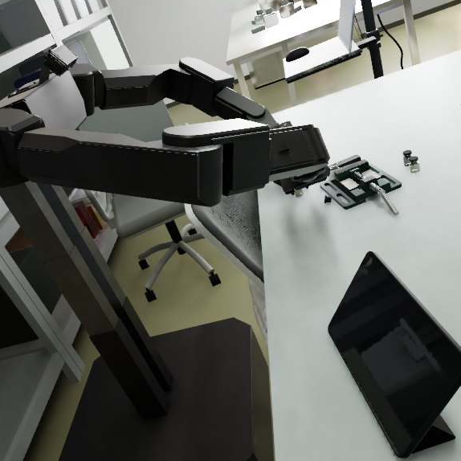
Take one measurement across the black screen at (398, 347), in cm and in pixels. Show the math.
Actual size ≈ 25.1 cm
Endpoints: (357, 271), (450, 440)
Size in pixels = sqrt((450 - 357)^2 + (440 - 271)^2) = 193 px
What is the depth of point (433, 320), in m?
0.546
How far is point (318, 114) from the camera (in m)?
1.593
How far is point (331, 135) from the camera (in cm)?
141.0
